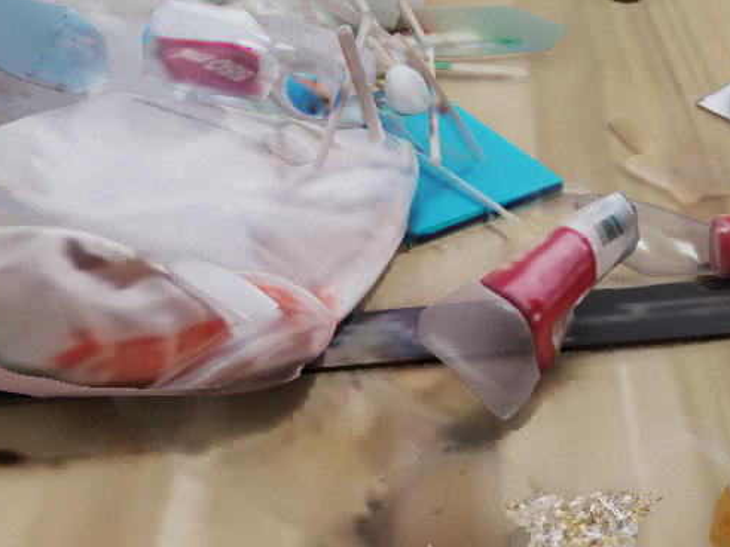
### How far do you reckon the white plastic bag at 54,168 is from the long black ruler at 660,324? Answer in mm. Just the number.
314

### How far into the scene is the long black ruler at 660,324, counting from the camera? Answer in mm. Just the number.
650

### Along the viewing direction, how far away is the white plastic bag at 54,168? Answer in mm. Just the number.
655

### Depth check: which is nearer the camera, the spot at 391,43 or the spot at 381,350?
spot at 381,350

### Measure the spot at 112,33 to the spot at 391,43, straight line. Answer in mm. Just the number.
212

### Please give distance of the spot at 18,131 from the spot at 26,45. Answer in mm. Just the number.
139

### Camera-to-spot at 112,33 range? Answer in mm. Just the number.
884

